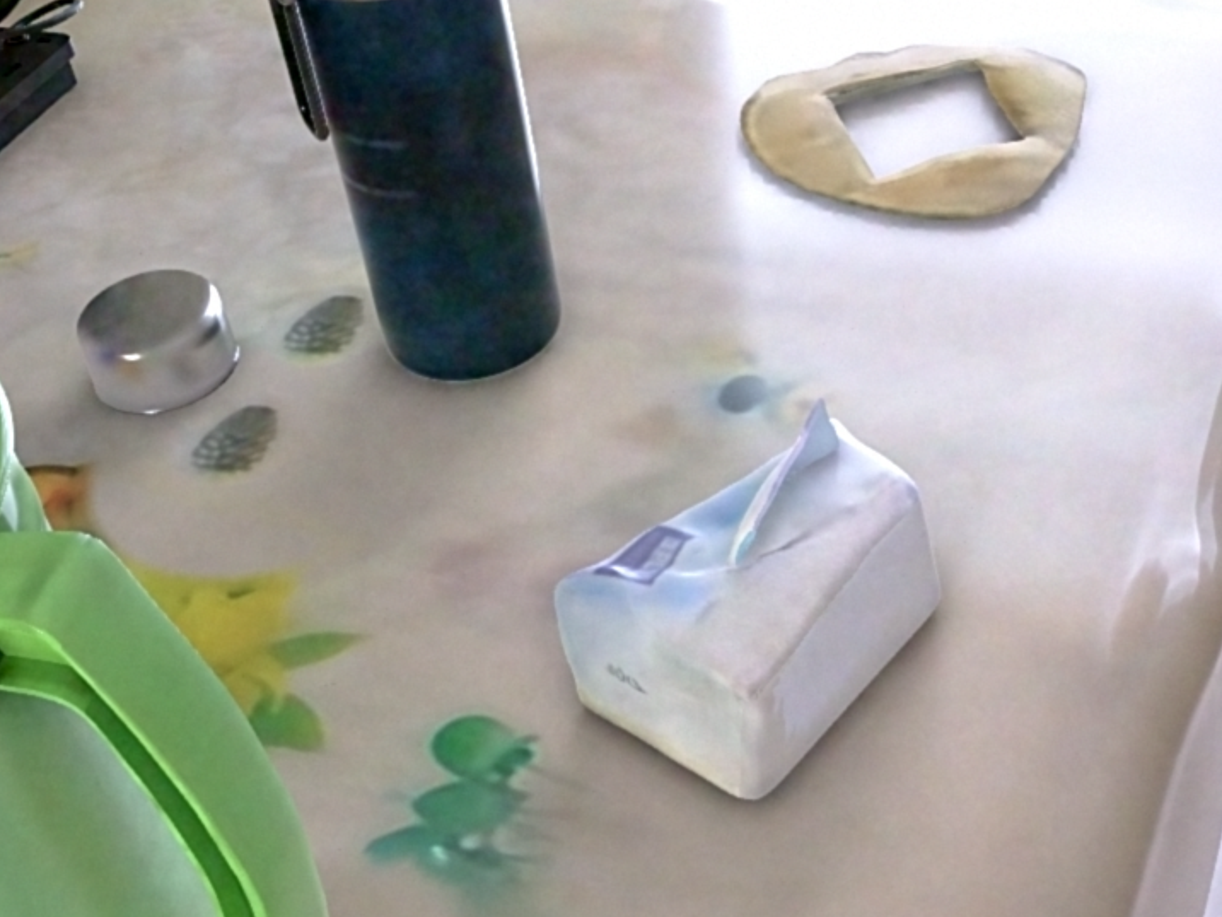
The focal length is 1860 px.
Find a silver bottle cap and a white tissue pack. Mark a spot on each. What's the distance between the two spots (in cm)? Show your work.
Silver bottle cap: at (122, 332), depth: about 85.7 cm
White tissue pack: at (717, 670), depth: about 61.5 cm
Offset across the image: about 28.9 cm
Depth offset = 85.7 - 61.5 = 24.2 cm
Straight-line distance = sqrt(offset across the image^2 + depth offset^2) = sqrt(28.9^2 + 24.2^2) = 37.7 cm
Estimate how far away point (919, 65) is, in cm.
98.7
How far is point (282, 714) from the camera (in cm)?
71.3
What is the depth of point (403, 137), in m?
0.76
